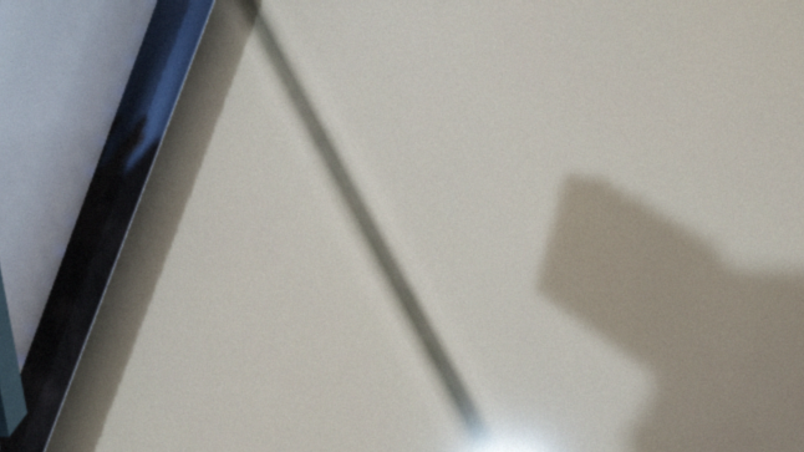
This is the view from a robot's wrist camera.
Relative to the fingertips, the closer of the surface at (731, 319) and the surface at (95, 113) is the surface at (731, 319).
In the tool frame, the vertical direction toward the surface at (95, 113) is down.
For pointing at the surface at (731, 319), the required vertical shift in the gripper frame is down.
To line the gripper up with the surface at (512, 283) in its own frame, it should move 1.8 cm right and 4.3 cm down.
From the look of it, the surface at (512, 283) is 19.2 cm from the camera.
